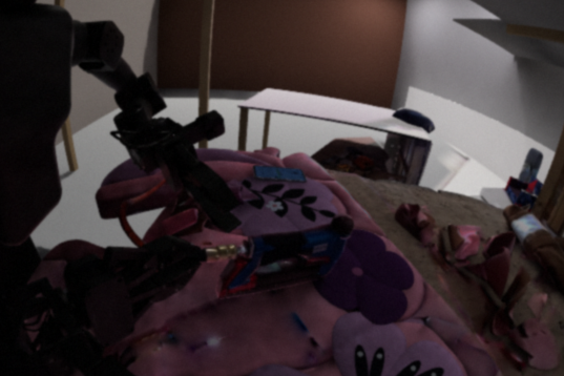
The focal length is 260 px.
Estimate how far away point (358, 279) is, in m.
0.456
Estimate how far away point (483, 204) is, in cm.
96.2
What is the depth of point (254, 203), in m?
0.676
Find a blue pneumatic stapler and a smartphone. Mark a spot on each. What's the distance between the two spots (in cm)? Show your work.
Blue pneumatic stapler: at (242, 279), depth ≈ 36.8 cm
Smartphone: at (278, 176), depth ≈ 79.0 cm
Difference across the image ≈ 17.6 cm
Depth difference = 79.0 − 36.8 = 42.2 cm
Distance = √(difference across the image² + depth difference²) = √(17.6² + 42.2²) = 45.7 cm
